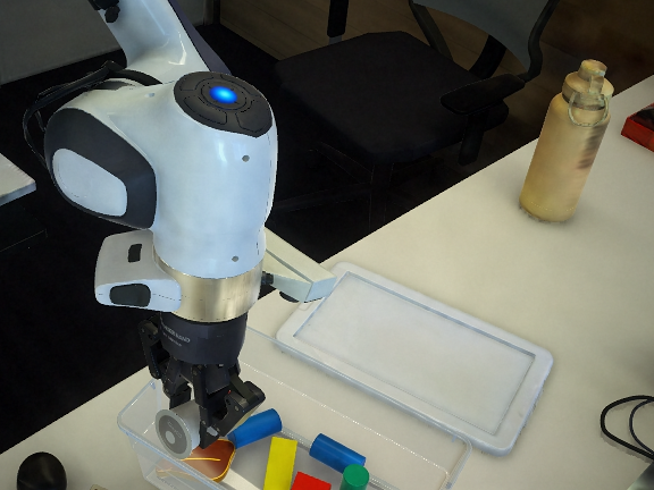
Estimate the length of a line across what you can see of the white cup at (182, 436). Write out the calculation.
Physical span ≈ 4.5 cm
Opposite edges: (173, 407), (189, 455)
Span in pixels = √((189 - 173)² + (455 - 407)²) = 51 px
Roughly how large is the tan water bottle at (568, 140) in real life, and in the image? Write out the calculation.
Physical span ≈ 26.5 cm
Opposite edges: (538, 218), (599, 61)
Span in pixels = √((599 - 538)² + (218 - 61)²) = 168 px
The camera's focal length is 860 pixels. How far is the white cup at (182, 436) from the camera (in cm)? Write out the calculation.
Distance from the camera = focal length × physical span / span in pixels = 860 × 4.5 / 51 = 75.9 cm
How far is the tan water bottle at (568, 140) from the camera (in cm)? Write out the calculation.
Distance from the camera = focal length × physical span / span in pixels = 860 × 26.5 / 168 = 135.7 cm
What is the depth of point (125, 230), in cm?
245.7
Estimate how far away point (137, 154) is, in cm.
59.8
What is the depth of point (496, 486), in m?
1.00
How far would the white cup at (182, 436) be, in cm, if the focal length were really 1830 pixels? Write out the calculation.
Distance from the camera = focal length × physical span / span in pixels = 1830 × 4.5 / 51 = 161.5 cm
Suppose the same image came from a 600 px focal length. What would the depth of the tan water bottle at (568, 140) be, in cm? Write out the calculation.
Distance from the camera = focal length × physical span / span in pixels = 600 × 26.5 / 168 = 94.6 cm
